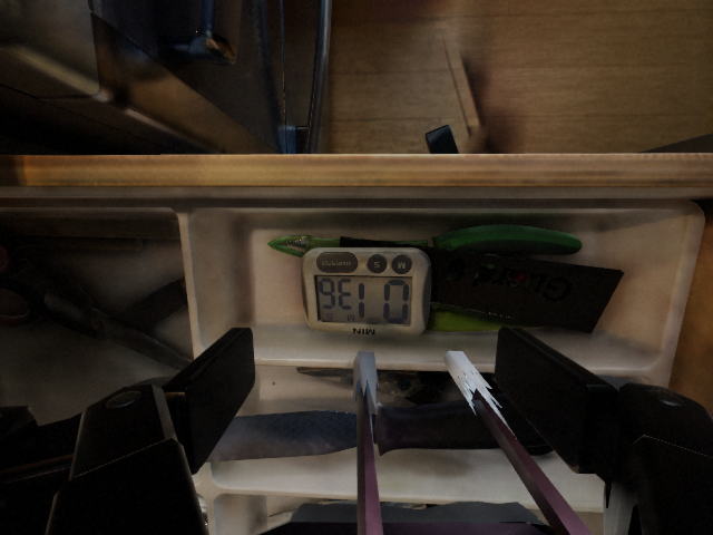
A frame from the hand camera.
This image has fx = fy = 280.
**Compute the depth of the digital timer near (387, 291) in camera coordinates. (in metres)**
0.18m.

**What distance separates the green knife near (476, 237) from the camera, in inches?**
7in.

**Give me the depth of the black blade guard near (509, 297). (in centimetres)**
18cm.

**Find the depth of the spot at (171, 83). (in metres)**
0.18m.

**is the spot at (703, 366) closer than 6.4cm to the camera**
No.

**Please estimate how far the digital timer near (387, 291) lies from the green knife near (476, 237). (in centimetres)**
7cm.

